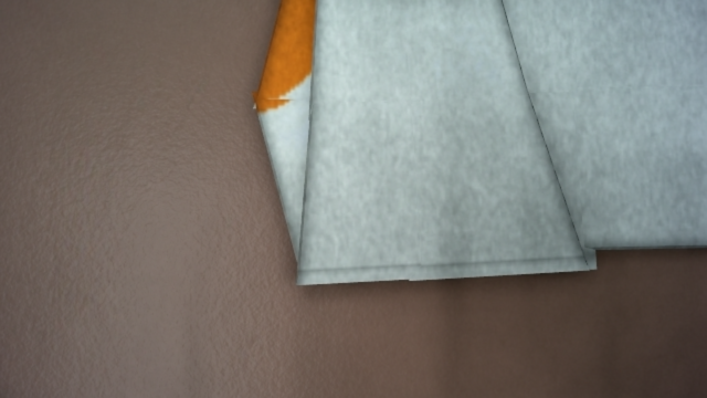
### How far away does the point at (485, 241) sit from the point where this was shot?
Roughly 278 millimeters.

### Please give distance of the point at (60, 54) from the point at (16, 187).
61 millimeters

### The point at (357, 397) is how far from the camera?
Close to 279 millimeters.

